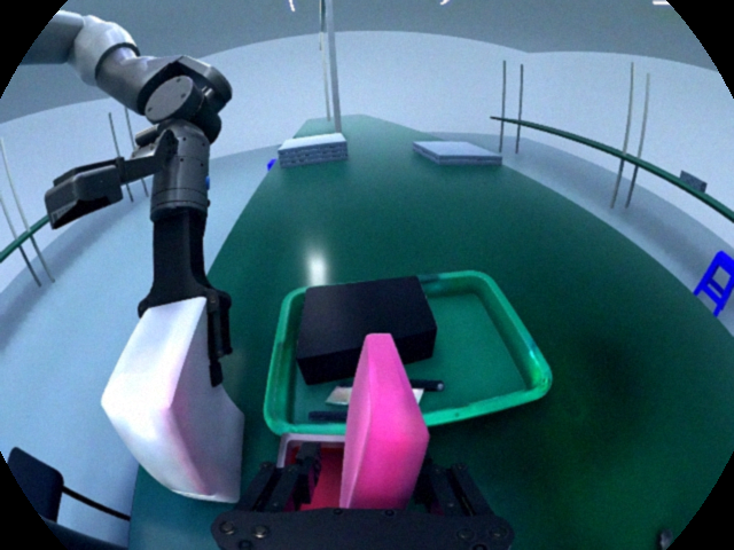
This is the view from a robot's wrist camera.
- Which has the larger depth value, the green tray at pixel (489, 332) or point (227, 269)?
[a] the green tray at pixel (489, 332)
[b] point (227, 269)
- [b]
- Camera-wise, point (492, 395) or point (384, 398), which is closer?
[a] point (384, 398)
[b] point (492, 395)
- [a]
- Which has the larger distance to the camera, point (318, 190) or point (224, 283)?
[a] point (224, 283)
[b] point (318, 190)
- [b]
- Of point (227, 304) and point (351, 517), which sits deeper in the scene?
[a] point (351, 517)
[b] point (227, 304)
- [b]
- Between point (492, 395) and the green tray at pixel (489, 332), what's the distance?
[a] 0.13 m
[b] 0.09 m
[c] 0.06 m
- [b]
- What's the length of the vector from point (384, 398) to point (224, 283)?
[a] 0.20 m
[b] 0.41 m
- [b]
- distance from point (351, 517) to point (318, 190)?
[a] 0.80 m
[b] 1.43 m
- [a]
